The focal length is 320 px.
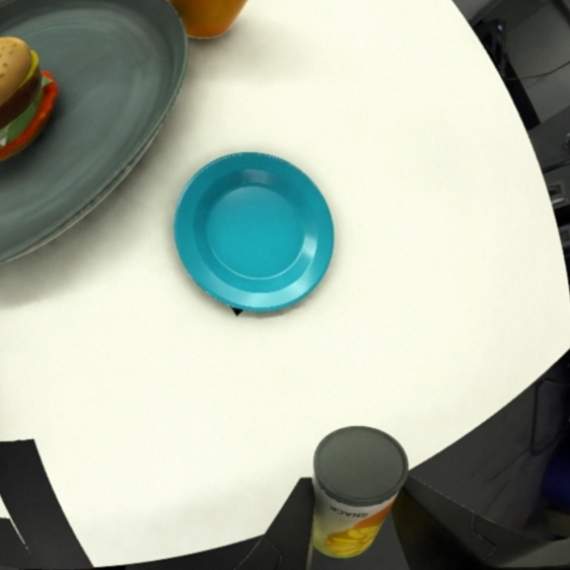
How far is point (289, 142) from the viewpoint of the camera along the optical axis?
0.688ft

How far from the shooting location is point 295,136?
0.212m

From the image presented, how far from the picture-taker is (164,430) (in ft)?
0.538

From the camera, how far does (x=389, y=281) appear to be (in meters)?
0.222

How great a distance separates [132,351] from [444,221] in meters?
0.259

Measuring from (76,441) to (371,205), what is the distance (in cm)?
25.6

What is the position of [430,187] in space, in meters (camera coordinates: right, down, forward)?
(0.126, -0.086, 0.248)

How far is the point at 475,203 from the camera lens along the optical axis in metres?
0.267

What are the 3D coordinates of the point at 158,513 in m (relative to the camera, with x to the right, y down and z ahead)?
(-0.081, 0.144, 0.154)

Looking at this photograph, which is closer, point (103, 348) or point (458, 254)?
point (103, 348)

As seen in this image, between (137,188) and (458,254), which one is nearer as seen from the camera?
(137,188)

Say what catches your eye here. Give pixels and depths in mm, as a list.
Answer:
- small blue plate [262,202]: 195 mm
- small toy can [372,480]: 73 mm

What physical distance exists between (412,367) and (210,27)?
304 millimetres

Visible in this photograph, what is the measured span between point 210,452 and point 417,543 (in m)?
0.141

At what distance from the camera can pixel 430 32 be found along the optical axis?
0.299 m

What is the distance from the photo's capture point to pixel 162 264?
0.575 feet

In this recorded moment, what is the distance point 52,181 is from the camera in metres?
0.151

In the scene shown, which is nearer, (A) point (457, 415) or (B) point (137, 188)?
(B) point (137, 188)
